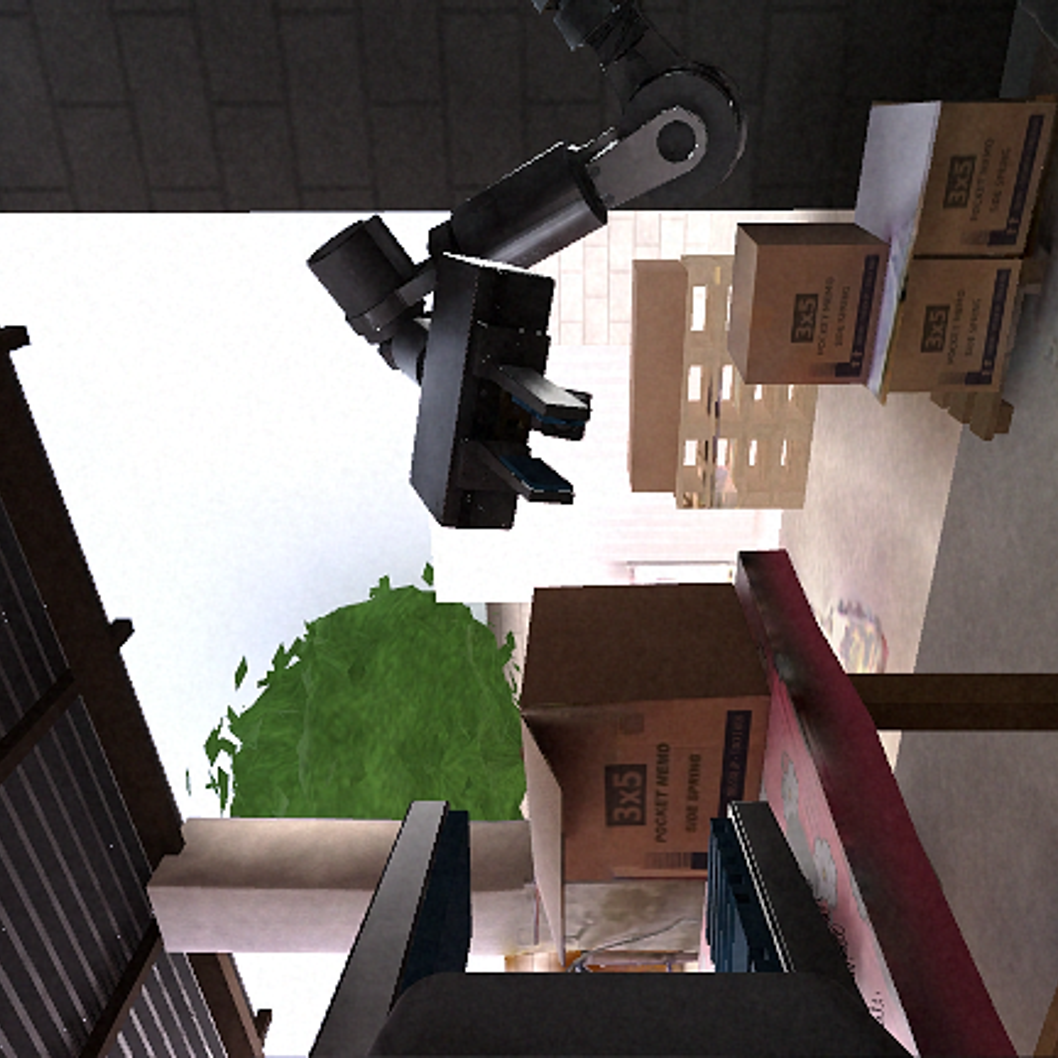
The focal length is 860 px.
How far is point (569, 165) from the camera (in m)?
0.546
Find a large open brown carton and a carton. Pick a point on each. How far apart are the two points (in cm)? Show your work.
Large open brown carton: pixel (625, 709), depth ≈ 103.2 cm
Carton: pixel (806, 270), depth ≈ 190.6 cm
Difference in the image plane ≈ 91.6 cm
Depth difference = 190.6 - 103.2 = 87.4 cm
Straight-line distance = sqrt(difference in the image plane^2 + depth difference^2) = sqrt(91.6^2 + 87.4^2) = 126.6 cm
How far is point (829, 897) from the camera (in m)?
0.800
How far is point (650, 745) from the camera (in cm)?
105.7
